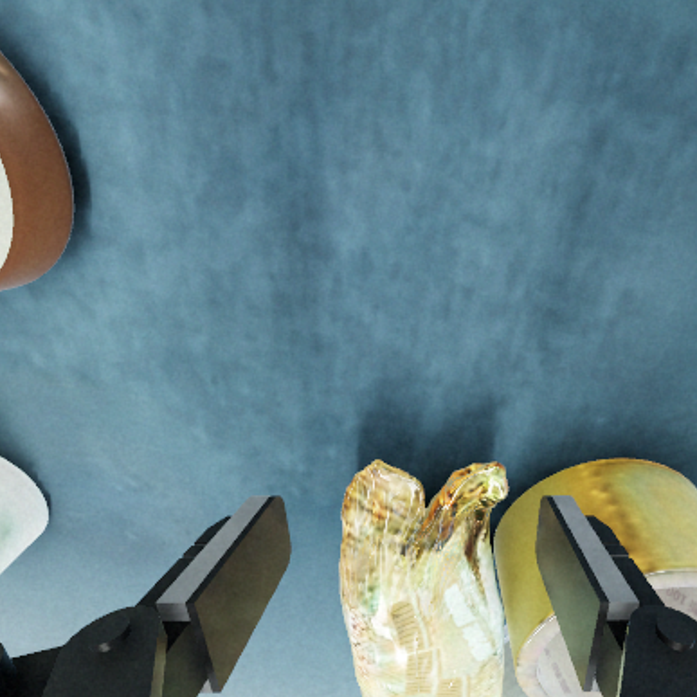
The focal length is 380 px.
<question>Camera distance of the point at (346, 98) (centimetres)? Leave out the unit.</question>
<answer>11.3</answer>
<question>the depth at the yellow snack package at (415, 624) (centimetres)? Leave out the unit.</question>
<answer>10.3</answer>
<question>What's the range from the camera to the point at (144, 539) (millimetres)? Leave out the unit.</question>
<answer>186</answer>
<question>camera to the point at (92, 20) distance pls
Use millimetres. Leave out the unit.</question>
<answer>123</answer>
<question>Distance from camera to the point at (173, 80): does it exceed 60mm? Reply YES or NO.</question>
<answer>YES</answer>
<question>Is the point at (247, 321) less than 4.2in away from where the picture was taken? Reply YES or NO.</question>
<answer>NO</answer>
